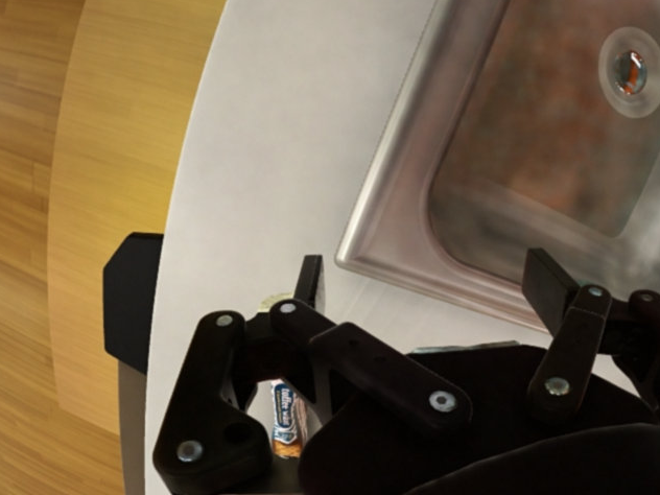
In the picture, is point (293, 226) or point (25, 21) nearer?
point (293, 226)

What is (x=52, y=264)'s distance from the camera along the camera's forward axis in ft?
4.136

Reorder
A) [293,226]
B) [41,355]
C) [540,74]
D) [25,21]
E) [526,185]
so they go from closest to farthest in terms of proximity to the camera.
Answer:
[293,226] < [540,74] < [526,185] < [25,21] < [41,355]

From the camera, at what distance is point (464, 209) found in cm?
34.0

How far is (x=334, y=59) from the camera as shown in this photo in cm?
20.9

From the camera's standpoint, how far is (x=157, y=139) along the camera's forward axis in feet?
3.545

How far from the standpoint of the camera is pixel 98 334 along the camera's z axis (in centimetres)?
136.7

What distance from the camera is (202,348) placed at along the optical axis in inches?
3.96

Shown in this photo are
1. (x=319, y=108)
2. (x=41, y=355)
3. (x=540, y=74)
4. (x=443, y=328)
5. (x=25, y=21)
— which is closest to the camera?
(x=319, y=108)

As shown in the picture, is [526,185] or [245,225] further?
[526,185]

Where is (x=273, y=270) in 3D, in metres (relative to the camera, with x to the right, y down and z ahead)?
(-0.037, 0.015, 0.261)

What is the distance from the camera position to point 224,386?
3.56 inches

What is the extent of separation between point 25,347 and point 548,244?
1959 mm

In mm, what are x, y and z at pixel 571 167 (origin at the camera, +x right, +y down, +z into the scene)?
(226, -76, 331)

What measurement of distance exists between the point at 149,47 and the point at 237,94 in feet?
3.288

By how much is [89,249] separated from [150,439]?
1.114 metres

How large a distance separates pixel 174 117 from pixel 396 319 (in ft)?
3.309

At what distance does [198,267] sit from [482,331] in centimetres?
20.2

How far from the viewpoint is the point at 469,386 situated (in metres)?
0.085

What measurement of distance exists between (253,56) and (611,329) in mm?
215

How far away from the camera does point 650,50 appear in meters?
0.280

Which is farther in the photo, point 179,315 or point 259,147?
point 179,315

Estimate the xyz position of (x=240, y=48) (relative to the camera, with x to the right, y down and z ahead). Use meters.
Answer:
(-0.052, -0.112, 0.208)
